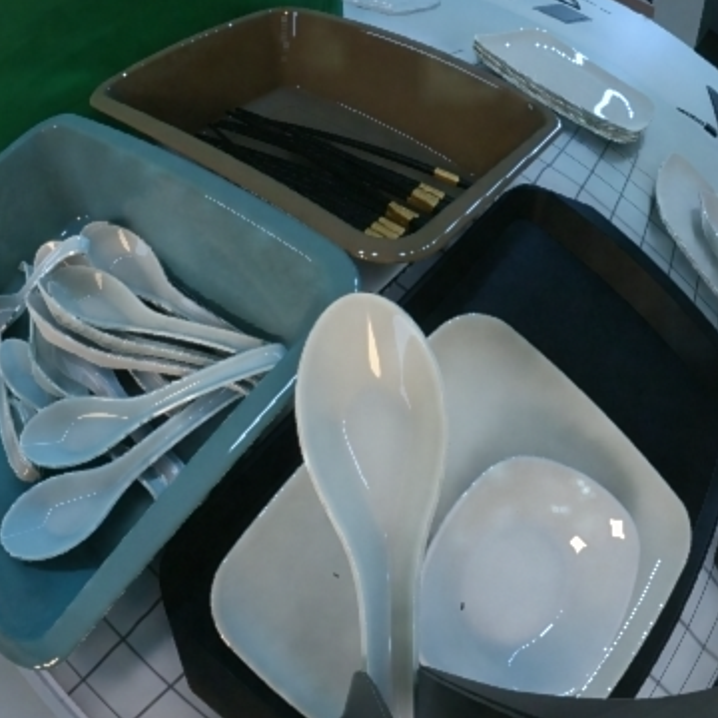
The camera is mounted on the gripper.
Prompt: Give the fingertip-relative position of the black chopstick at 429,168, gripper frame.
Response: Right 7.6 centimeters; up 20.0 centimeters; forward 25.8 centimeters.

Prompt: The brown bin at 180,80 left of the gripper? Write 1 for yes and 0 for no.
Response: 1

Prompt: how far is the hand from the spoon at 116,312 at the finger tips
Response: 23.7 centimeters.

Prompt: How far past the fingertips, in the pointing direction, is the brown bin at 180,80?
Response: 25.8 centimeters.

